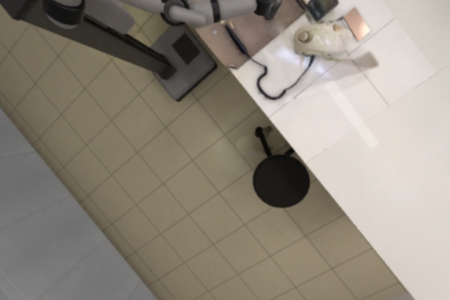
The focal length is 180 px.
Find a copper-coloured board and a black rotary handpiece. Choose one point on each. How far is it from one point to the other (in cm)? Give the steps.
Copper-coloured board: at (349, 19), depth ≈ 77.8 cm
Black rotary handpiece: at (236, 41), depth ≈ 83.6 cm
Gap in the image plane ≈ 47.6 cm
Depth gap = 83.6 − 77.8 = 5.8 cm
Straight-line distance = √(gap in the image plane² + depth gap²) = √(47.6² + 5.8²) = 48.0 cm
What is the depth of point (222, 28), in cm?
86.0
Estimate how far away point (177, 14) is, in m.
0.524
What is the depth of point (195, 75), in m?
1.520
